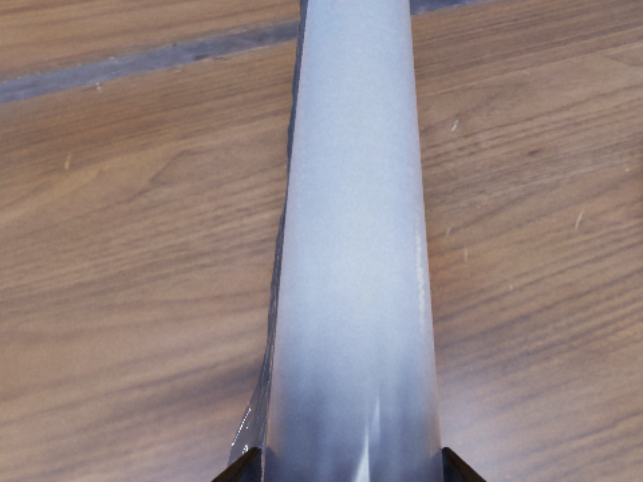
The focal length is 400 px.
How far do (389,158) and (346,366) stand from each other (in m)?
0.061

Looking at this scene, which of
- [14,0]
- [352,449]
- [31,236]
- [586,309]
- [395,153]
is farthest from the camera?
[14,0]

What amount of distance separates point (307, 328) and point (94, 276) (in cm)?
15.9

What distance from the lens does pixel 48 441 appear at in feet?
0.612

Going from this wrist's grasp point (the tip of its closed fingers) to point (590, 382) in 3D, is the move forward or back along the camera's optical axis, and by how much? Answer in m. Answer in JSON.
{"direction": "forward", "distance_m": 0.071}

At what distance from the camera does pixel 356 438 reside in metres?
0.087

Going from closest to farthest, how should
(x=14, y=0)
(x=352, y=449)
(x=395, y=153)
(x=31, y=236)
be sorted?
(x=352, y=449) → (x=395, y=153) → (x=31, y=236) → (x=14, y=0)

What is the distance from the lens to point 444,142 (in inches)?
9.20

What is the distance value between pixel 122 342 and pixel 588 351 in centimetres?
22.5

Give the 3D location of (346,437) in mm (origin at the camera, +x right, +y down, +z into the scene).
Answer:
(6, 43, 87)

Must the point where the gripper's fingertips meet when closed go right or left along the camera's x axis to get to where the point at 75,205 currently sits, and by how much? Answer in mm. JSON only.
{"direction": "left", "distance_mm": 139}

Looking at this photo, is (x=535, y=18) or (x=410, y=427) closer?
(x=410, y=427)

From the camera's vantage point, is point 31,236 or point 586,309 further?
point 31,236

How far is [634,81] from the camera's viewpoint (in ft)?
0.800

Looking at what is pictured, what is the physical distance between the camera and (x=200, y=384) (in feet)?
0.626

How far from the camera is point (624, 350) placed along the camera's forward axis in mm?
183

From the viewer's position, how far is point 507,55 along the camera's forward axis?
25.7cm

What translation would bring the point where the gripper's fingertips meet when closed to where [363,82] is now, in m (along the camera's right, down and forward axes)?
(0.007, -0.109, 0.019)

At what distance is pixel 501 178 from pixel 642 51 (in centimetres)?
14.9

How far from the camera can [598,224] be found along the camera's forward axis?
0.208 metres

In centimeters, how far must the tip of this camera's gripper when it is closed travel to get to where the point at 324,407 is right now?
2.8

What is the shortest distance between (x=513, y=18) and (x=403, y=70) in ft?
0.639

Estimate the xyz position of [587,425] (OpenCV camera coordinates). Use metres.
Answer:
(0.121, 0.084, 0.173)

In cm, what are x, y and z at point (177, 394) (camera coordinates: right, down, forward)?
(-6.5, 7.0, 19.0)

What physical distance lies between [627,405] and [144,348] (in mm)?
228

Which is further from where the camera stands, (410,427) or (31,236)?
(31,236)

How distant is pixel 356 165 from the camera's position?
0.115 m
